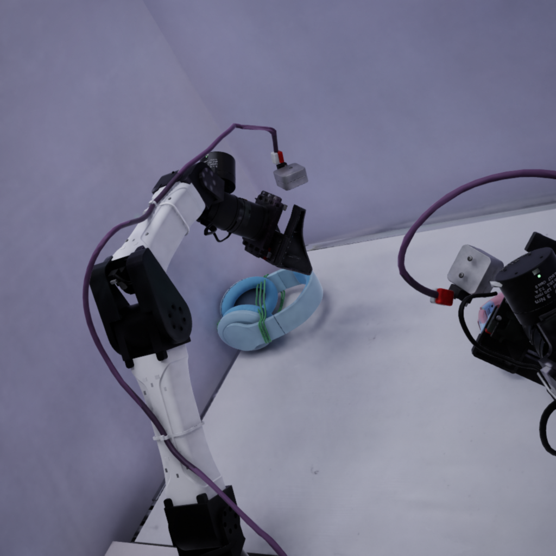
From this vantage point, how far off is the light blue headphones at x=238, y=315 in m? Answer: 1.49
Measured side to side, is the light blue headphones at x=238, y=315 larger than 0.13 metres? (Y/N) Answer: Y.
